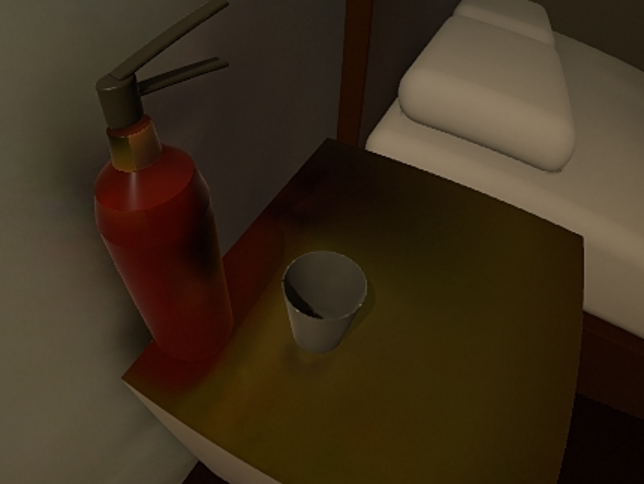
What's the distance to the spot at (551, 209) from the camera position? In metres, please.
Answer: 0.701 metres
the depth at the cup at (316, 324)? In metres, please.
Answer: 0.313 metres
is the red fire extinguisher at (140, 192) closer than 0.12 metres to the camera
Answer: No
